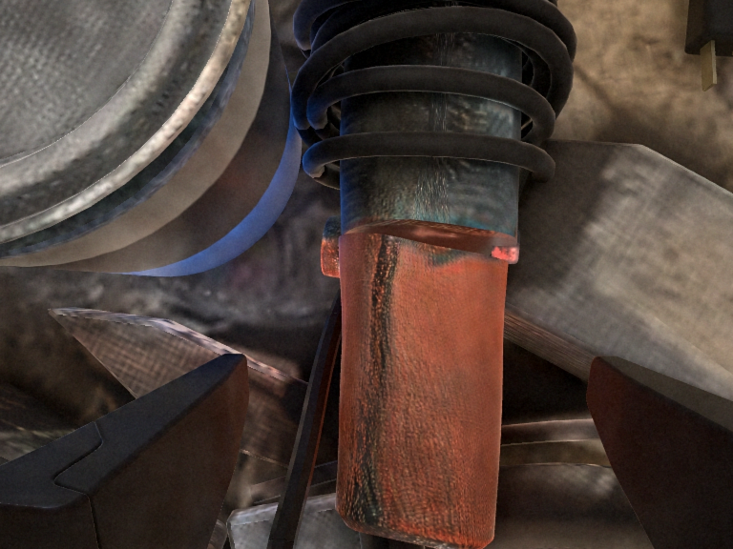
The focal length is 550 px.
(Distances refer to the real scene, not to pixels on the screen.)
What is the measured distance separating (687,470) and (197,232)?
0.351 feet

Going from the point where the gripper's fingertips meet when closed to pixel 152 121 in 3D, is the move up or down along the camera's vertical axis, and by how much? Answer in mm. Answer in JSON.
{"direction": "up", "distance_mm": 44}

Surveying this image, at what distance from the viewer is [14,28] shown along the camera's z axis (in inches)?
3.41

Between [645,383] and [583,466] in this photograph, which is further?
[583,466]

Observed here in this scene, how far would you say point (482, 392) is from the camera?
129 millimetres

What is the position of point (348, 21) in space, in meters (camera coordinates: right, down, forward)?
(-0.005, -0.065, 0.142)

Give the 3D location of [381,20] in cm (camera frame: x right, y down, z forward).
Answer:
(0.3, -6.0, 13.0)

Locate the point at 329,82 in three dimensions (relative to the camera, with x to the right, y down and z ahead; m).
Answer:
(-0.009, -0.049, 0.141)

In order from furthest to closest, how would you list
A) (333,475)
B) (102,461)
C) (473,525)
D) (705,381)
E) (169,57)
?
1. (333,475)
2. (705,381)
3. (473,525)
4. (169,57)
5. (102,461)

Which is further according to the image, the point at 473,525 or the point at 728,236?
the point at 728,236

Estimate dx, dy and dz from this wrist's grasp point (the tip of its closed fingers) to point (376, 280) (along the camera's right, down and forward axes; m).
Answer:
(-0.008, -0.019, 0.026)

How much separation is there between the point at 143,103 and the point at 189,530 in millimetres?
63

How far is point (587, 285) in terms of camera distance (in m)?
0.150

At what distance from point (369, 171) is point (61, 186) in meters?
0.074

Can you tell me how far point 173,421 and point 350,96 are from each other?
0.097m

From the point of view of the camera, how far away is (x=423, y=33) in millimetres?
130

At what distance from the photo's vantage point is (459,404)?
0.127 meters

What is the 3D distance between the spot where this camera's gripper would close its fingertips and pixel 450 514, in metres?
0.037

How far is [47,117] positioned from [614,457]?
108 mm

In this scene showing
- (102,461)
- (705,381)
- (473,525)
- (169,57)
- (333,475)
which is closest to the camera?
(102,461)

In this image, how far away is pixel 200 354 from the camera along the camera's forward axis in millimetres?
181

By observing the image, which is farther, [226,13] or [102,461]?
[226,13]

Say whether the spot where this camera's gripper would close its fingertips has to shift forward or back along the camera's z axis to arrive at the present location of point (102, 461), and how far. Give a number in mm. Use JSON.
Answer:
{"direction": "back", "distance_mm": 46}

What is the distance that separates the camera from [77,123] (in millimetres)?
86

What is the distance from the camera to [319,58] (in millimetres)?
139

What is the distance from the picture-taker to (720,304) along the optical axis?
15.1 cm
